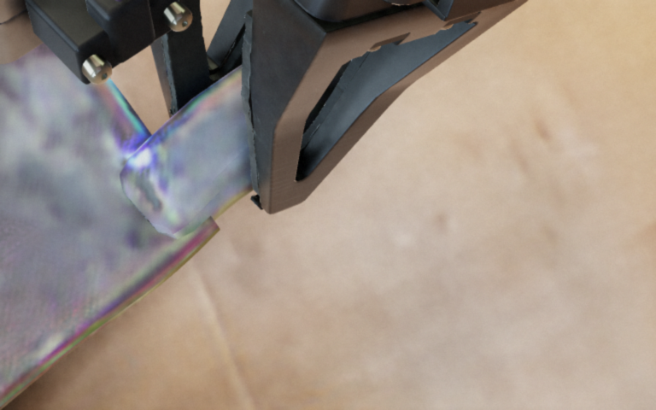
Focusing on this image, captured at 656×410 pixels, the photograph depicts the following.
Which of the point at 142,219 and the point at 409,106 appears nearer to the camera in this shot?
the point at 142,219

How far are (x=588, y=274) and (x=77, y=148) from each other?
0.12 m

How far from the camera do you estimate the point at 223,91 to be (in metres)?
0.52

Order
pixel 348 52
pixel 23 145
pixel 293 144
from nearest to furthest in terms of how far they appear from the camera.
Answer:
pixel 348 52 < pixel 293 144 < pixel 23 145

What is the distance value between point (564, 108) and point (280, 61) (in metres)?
0.13

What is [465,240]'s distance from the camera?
1.828 feet

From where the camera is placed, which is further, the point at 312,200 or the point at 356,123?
the point at 312,200

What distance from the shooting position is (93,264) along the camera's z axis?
514 millimetres

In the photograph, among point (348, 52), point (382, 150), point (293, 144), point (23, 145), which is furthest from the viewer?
point (382, 150)

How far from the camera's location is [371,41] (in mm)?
461

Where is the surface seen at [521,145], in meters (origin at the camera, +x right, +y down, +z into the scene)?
(0.047, -0.014, 0.570)

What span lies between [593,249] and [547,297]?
0.02 metres

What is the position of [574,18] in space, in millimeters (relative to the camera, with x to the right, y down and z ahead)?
(61, -46, 587)

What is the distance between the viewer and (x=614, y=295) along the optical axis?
1.806 feet

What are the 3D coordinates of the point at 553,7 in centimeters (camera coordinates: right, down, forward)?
(5.6, -4.9, 58.8)

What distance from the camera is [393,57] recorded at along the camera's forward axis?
1.653 feet

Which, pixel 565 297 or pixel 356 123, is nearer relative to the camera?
pixel 356 123

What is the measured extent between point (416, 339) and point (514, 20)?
0.09m

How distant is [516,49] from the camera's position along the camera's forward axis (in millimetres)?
582

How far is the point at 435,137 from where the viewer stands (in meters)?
0.57

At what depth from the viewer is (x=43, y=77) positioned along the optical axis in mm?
540

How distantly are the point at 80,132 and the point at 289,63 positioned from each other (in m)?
0.08

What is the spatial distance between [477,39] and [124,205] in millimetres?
112
